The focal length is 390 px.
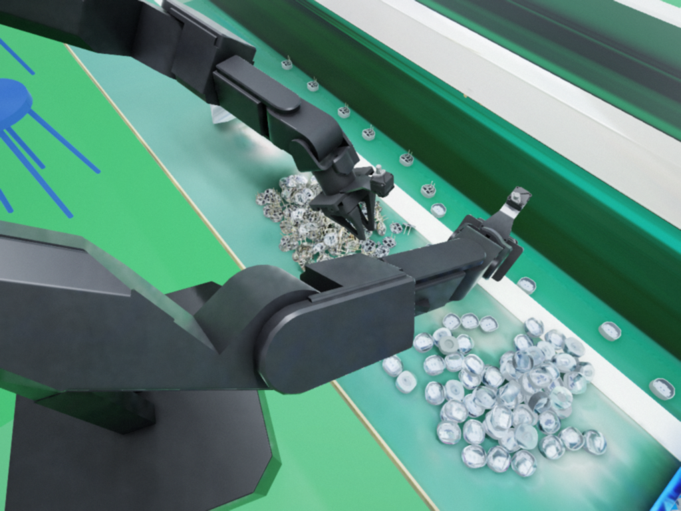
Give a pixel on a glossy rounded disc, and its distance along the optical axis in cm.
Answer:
[469, 433], 53.0 cm

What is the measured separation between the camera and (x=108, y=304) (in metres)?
0.253

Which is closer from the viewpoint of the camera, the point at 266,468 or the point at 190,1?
the point at 266,468

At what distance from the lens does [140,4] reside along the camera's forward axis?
598 mm

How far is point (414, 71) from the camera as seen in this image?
1.026 m

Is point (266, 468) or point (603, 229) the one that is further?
point (266, 468)

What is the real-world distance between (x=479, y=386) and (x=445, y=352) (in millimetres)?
63

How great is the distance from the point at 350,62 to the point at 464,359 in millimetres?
833

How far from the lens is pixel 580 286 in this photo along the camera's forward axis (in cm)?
67.6

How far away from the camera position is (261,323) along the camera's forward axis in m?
0.320

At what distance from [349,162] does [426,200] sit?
0.849ft

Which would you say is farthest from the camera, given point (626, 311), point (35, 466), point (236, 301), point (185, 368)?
point (35, 466)

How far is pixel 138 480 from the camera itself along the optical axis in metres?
0.926

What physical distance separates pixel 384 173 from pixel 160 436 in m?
0.884

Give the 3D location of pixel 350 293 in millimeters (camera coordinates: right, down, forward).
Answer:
(9, 33, 347)

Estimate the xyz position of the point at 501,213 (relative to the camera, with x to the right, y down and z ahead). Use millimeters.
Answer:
(248, -65, 598)

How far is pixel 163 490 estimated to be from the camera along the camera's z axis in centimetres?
91.5

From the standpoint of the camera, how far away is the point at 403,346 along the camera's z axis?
0.395 m
